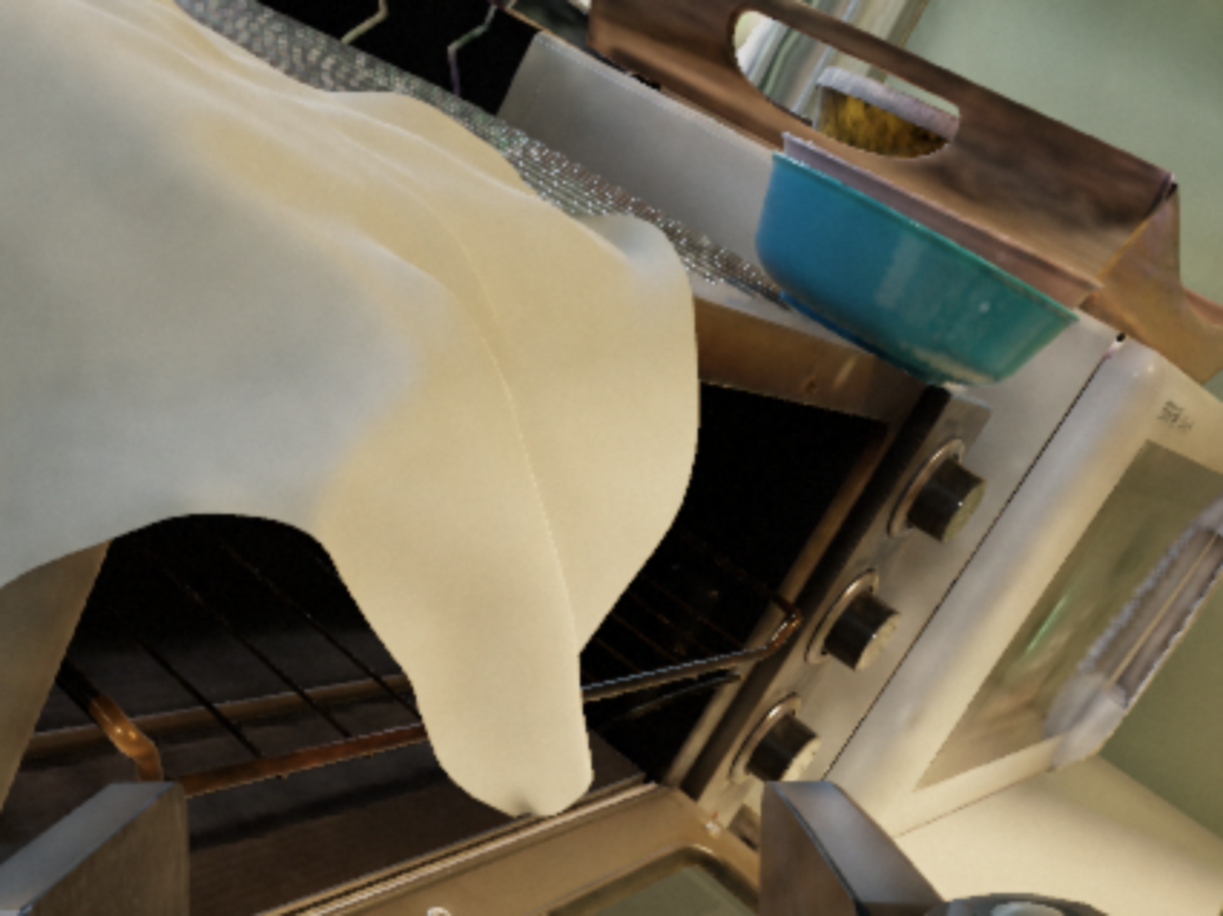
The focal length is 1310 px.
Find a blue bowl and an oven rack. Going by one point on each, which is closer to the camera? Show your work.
Blue bowl: pixel (894, 285), depth ≈ 39.8 cm
Oven rack: pixel (110, 725), depth ≈ 21.6 cm
Compare the depths: 21.6 < 39.8
Closer to the camera: oven rack
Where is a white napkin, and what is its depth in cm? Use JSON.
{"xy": [317, 317], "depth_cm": 15.9}
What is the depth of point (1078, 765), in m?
1.112
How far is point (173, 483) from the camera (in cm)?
14.3
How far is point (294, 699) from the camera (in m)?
0.412
